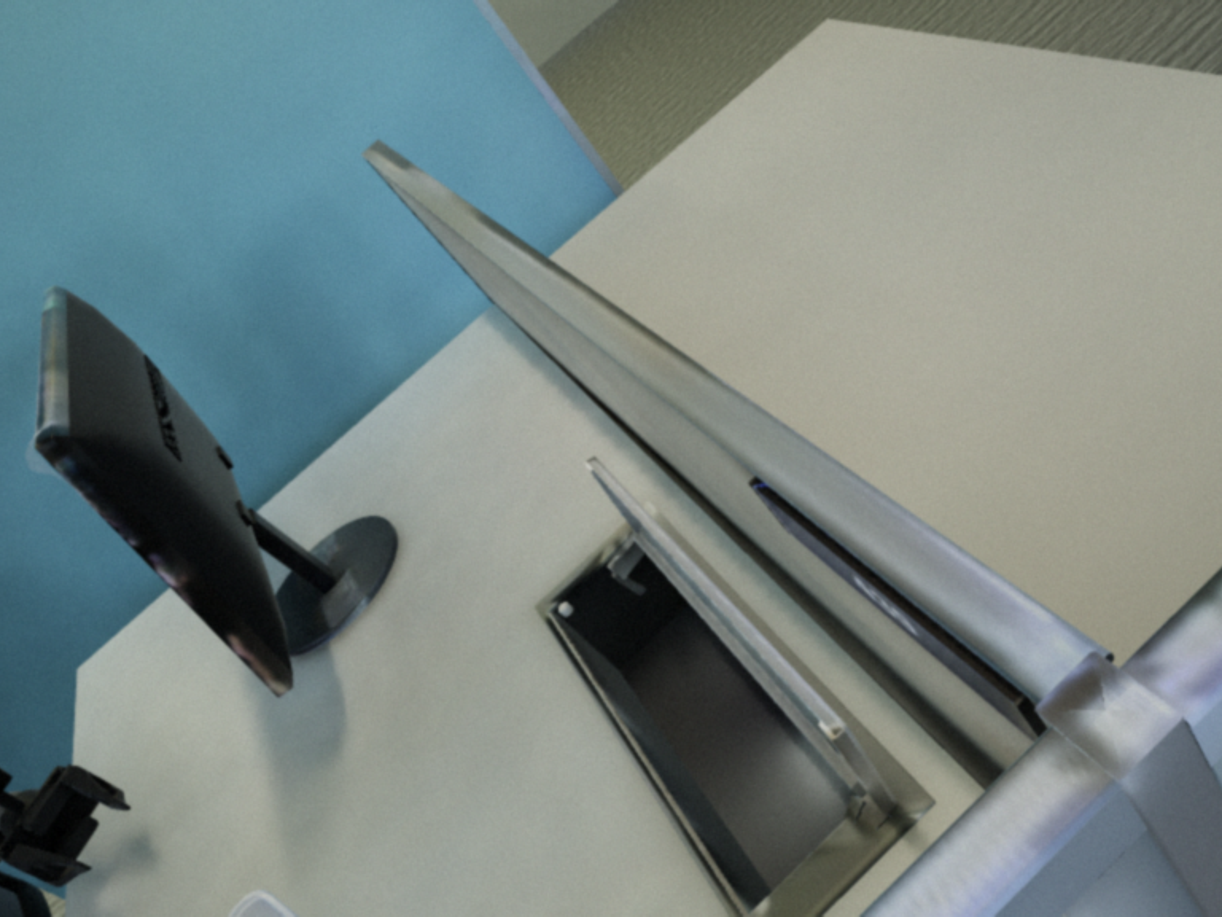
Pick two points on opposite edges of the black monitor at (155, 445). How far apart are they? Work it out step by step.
Real size: about 44.3 cm
Opposite edges: (39, 339), (349, 624)
Size in the image = sqrt((349 - 39)^2 + (624 - 339)^2) = 421 px
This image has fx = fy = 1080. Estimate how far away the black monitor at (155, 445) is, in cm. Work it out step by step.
Distance from the camera = focal length * real size / size in the image = 1080 * 44.3 / 421 = 113.6 cm
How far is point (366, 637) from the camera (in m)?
1.242
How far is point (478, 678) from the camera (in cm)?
108.5
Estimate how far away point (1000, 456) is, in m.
0.915
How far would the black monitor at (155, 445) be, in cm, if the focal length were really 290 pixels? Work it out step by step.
Distance from the camera = focal length * real size / size in the image = 290 * 44.3 / 421 = 30.5 cm
